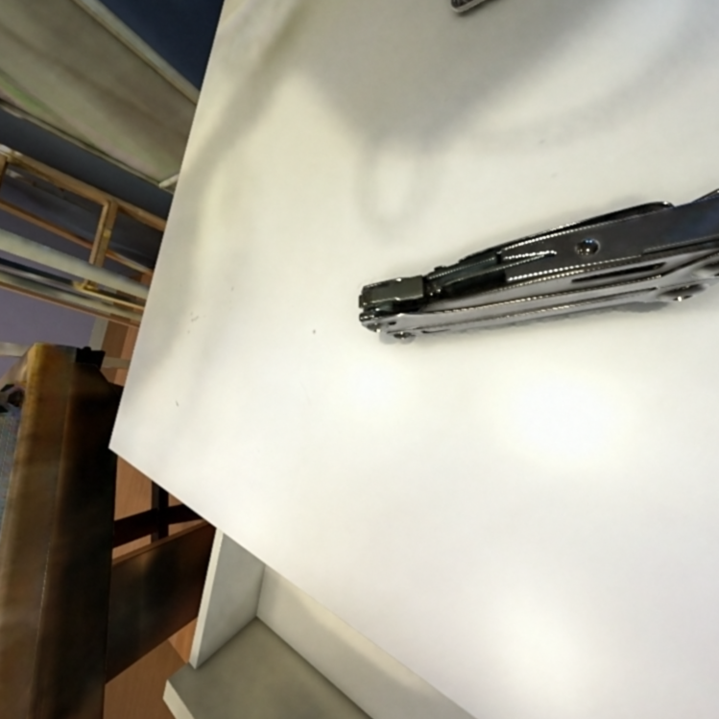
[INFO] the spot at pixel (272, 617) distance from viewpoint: 294 millimetres
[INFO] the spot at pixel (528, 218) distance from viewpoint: 99 millimetres
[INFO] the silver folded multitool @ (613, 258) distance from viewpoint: 57 millimetres
